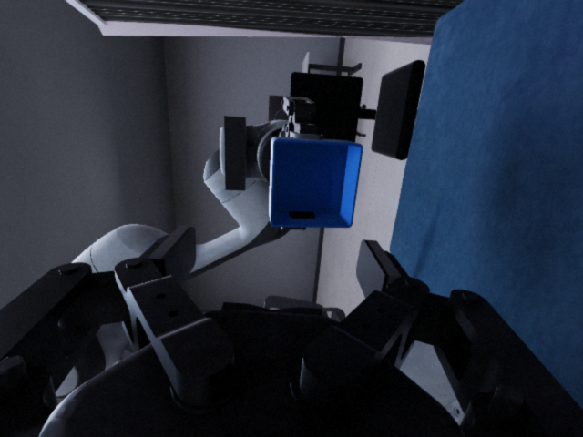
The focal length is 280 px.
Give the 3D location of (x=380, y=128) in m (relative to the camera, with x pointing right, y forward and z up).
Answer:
(0.506, 1.620, 0.511)

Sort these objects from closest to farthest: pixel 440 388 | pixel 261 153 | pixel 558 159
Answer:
pixel 261 153, pixel 558 159, pixel 440 388

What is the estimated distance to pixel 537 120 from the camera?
38.9cm

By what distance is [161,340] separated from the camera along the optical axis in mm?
60

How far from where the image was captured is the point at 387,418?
0.057 meters

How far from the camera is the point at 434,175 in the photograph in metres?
0.633

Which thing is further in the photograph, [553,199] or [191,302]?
[553,199]

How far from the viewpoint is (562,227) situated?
349 millimetres

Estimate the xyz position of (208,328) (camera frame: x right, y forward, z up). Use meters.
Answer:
(-0.019, 0.065, -0.025)

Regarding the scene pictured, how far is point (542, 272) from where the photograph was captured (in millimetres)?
372

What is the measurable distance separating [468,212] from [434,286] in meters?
0.184

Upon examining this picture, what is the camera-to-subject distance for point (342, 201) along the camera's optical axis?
24.8cm

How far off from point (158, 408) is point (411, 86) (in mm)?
1489

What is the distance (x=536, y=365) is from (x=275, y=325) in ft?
0.223

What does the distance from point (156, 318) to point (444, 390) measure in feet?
1.920

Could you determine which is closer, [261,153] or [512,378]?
[512,378]

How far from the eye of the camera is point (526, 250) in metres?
0.396

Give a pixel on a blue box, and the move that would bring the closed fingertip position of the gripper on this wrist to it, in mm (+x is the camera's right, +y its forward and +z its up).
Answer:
[326,193], offset (37, 91, 36)
